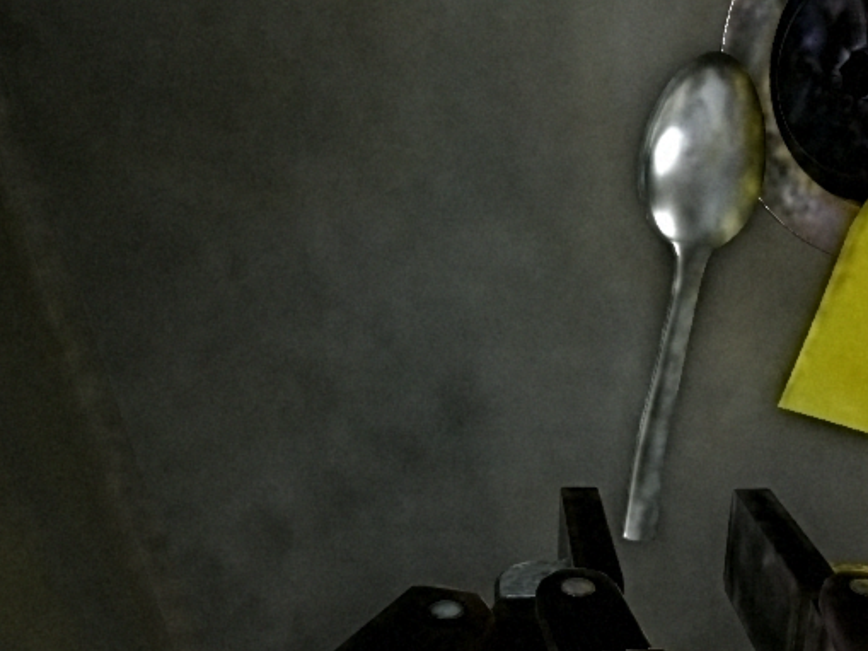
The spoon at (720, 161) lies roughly 14.1 cm from the fingertips.
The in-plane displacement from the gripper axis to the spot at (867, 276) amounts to 8.5 cm right and 3.0 cm up.
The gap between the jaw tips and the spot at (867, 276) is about 15.5 cm.
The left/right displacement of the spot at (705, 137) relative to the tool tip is 2.9 cm right.
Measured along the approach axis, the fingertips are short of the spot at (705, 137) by 12.0 cm.
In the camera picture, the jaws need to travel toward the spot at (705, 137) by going up.
